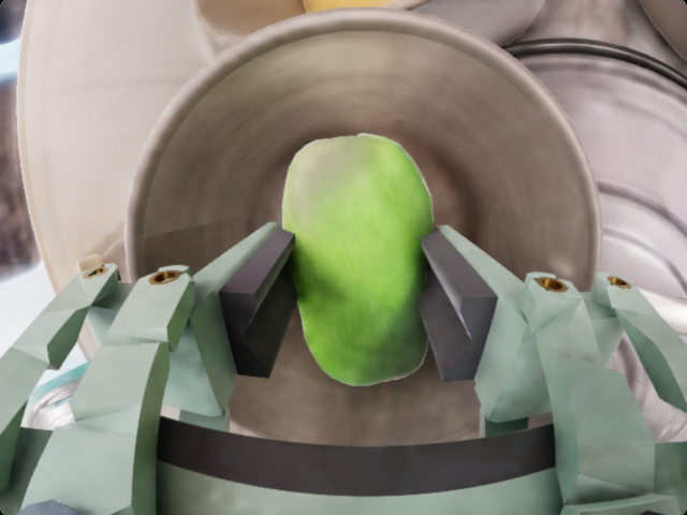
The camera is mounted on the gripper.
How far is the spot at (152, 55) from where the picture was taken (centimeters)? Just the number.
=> 13.3
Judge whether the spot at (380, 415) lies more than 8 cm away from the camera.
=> yes
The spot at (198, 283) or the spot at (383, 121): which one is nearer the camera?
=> spot at (198, 283)
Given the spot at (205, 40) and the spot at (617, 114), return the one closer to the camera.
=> spot at (617, 114)
